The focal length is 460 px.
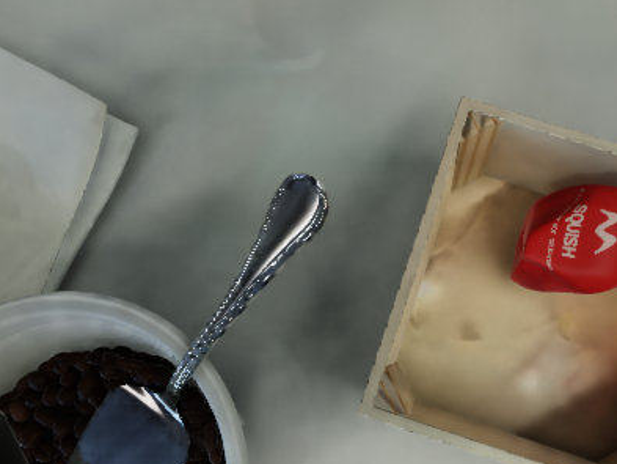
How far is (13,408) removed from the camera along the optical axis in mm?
233

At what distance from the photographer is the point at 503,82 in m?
0.245

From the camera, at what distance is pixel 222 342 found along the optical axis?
0.249m

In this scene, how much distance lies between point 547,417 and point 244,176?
0.202 metres

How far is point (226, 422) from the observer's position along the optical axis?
180 mm

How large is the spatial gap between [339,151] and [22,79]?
0.163 metres

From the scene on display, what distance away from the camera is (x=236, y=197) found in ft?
0.878

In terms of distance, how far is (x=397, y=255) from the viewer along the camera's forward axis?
23.6cm

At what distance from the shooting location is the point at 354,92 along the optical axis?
26.6 centimetres

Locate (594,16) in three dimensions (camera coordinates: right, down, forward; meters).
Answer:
(0.160, -0.120, 0.240)

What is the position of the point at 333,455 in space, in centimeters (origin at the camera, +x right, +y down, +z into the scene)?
(1.3, 11.2, 21.9)

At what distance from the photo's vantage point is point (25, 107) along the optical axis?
0.957 feet

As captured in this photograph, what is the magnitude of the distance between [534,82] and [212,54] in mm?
180

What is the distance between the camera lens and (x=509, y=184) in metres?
0.225

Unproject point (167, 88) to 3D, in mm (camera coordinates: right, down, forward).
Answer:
(-71, -75, 295)
